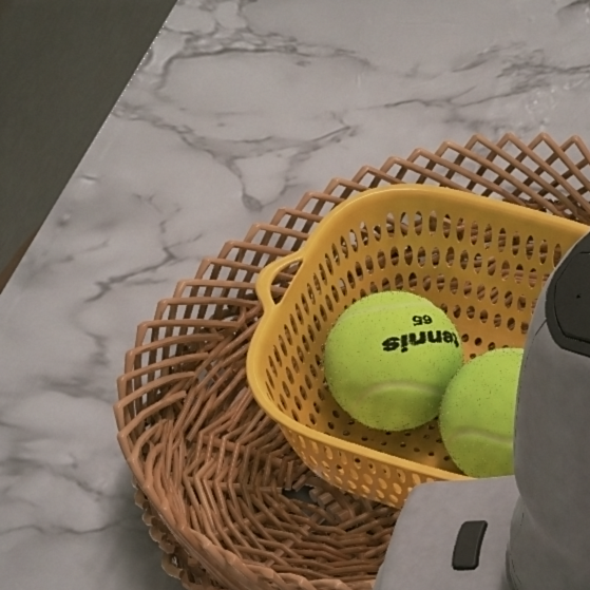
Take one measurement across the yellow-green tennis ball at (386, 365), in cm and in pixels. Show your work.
Actual size ≈ 6.3 cm
Endpoints: (359, 421), (422, 294)
Size in the image = √((422 − 359)² + (421 − 294)²) = 142 px
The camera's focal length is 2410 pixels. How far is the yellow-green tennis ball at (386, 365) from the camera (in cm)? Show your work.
Distance = focal length × actual size / size in the image = 2410 × 6.3 / 142 = 106.9 cm
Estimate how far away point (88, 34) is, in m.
1.787
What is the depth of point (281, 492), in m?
1.076
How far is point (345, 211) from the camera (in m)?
1.092
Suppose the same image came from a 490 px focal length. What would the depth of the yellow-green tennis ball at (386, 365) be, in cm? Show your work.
Distance = focal length × actual size / size in the image = 490 × 6.3 / 142 = 21.7 cm
